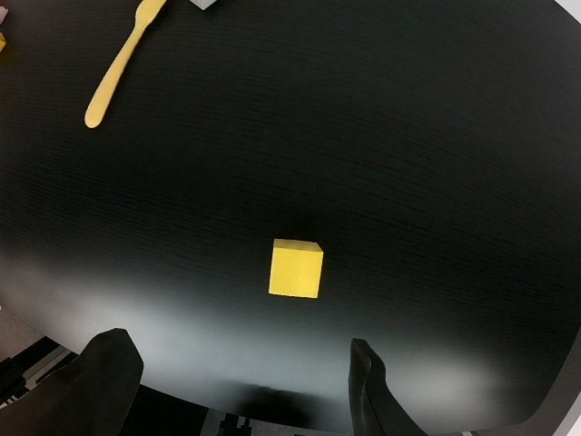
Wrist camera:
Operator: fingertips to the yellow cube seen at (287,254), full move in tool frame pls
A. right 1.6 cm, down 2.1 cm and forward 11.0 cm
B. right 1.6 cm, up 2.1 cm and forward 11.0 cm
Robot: A. right 1.6 cm, down 2.1 cm and forward 11.0 cm
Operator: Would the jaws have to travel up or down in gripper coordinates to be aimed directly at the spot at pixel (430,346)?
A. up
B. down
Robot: B. down
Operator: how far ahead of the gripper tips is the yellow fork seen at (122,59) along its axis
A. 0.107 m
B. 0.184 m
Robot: B. 0.184 m
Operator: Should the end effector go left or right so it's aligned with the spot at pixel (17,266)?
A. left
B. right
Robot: A. left
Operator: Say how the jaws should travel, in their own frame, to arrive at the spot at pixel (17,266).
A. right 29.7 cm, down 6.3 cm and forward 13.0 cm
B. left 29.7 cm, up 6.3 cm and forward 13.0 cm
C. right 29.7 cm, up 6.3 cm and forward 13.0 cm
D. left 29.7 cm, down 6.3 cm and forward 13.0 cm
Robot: D. left 29.7 cm, down 6.3 cm and forward 13.0 cm
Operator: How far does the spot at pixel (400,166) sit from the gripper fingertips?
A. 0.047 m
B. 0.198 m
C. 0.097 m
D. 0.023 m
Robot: B. 0.198 m
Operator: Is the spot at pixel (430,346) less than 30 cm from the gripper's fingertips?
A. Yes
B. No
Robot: A. Yes
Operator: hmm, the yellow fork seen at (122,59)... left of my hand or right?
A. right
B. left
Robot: B. left
